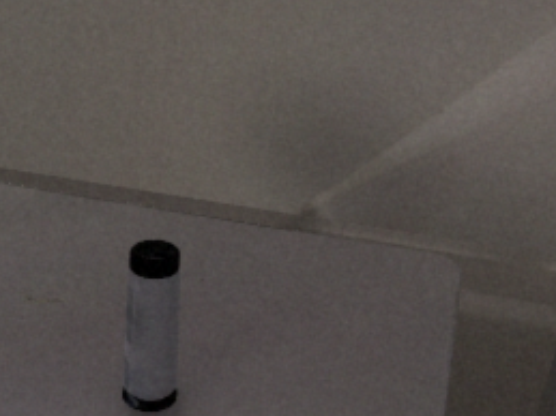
Question: What's the camera depth reading for the white thread cone at pixel (142, 380)? Tell me briefly.
Answer: 611 mm from the camera.

Question: please estimate depth for pixel (140, 374)
Tell me briefly.
Answer: 609 mm from the camera.

Question: If I drew a straight line from the white thread cone at pixel (142, 380) to pixel (134, 367), how long would it be? Tell me briefly.
Answer: 12 mm or so.

Question: From the camera, how far is pixel (153, 408)? Tell me briefly.
Answer: I'd estimate 623 mm.

Question: From the camera, how far is pixel (159, 348)? Tell me briefly.
Answer: 600 mm or so.

Question: Need depth of pixel (162, 279) from the camera. Tell me briefly.
Answer: It's roughly 576 mm from the lens.

